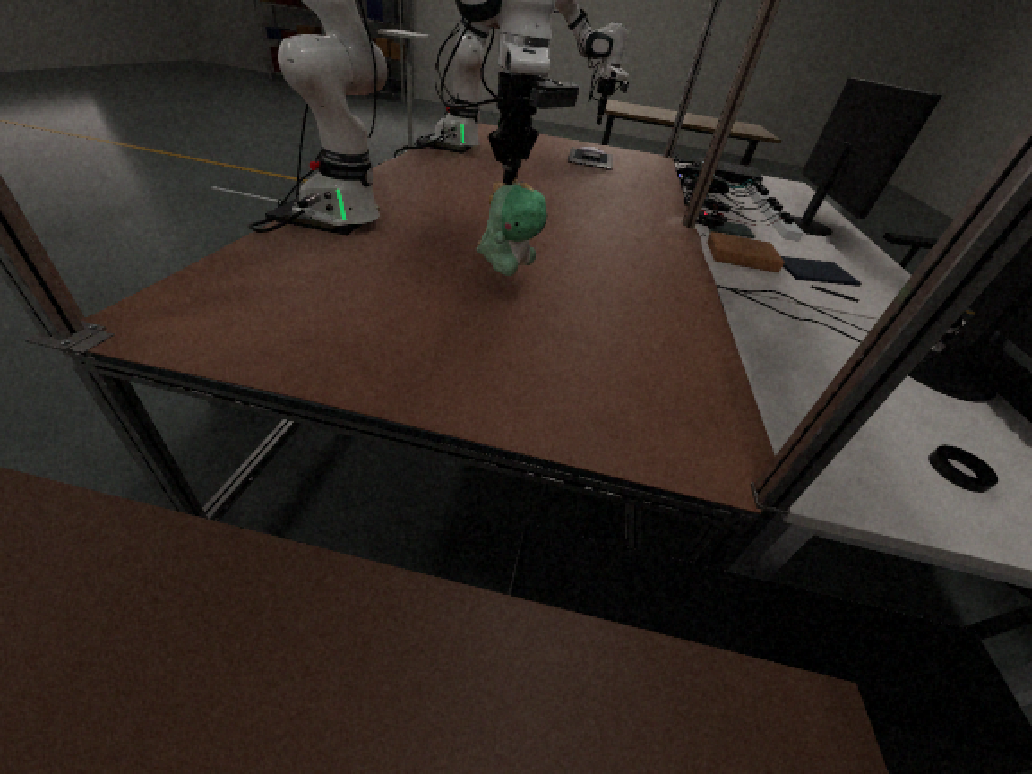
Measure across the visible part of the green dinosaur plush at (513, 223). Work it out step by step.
Physical size ~ 18.7 cm
Edges: (501, 273), (524, 183)
Apparent size = sqrt((524 - 501)**2 + (273 - 183)**2) = 93 px
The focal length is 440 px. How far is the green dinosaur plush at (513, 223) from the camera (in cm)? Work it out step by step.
Depth = focal length * physical size / apparent size = 440 * 18.7 / 93 = 88.5 cm
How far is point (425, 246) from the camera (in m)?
1.180
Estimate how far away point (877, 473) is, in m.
0.731
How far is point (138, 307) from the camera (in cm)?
82.3
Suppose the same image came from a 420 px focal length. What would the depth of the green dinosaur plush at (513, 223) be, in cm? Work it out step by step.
Depth = focal length * physical size / apparent size = 420 * 18.7 / 93 = 84.5 cm
